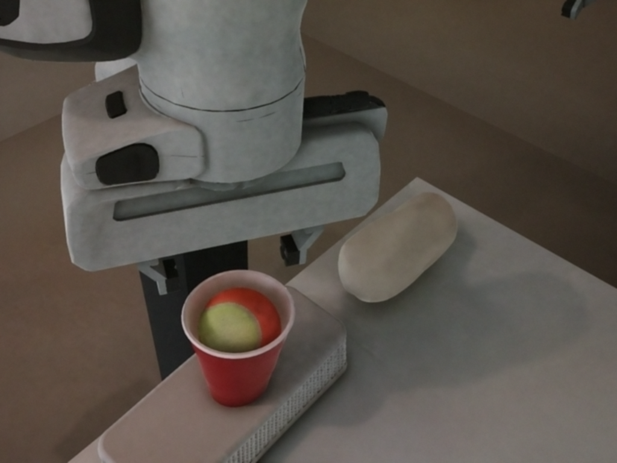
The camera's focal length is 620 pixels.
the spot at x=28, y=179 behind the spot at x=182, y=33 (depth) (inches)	64.7
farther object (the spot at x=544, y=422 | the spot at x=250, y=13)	spot at x=544, y=422
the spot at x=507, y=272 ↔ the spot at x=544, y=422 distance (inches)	7.6
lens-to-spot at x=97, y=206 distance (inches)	13.3
